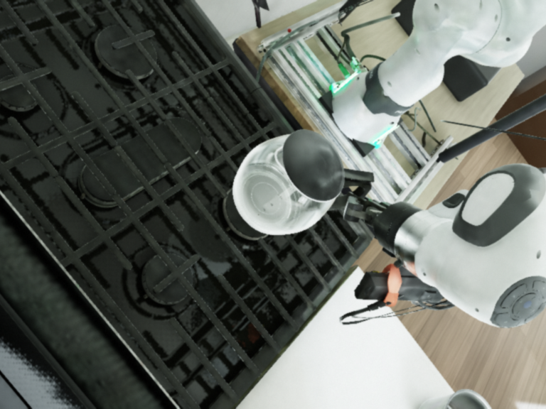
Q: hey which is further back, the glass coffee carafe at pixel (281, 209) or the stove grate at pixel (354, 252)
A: the stove grate
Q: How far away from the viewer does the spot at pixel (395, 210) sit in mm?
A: around 661 mm
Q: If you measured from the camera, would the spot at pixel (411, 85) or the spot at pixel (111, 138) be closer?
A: the spot at pixel (111, 138)
